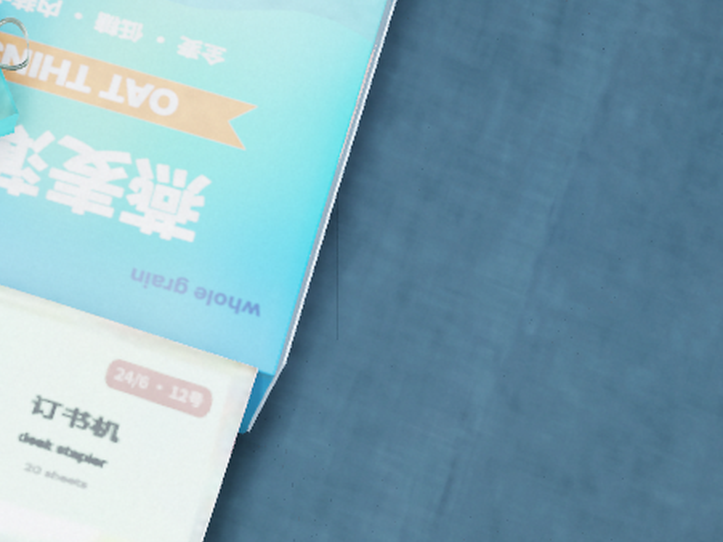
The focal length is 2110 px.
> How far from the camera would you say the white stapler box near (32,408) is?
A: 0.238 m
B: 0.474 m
B: 0.474 m
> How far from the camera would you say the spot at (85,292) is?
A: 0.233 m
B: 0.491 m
B: 0.491 m
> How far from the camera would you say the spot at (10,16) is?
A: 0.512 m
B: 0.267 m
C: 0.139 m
A: 0.512 m
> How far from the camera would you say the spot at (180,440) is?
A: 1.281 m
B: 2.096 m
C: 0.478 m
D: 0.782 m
C: 0.478 m
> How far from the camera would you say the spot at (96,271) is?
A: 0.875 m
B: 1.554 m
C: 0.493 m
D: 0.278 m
C: 0.493 m
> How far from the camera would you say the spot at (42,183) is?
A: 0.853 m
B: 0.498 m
B: 0.498 m
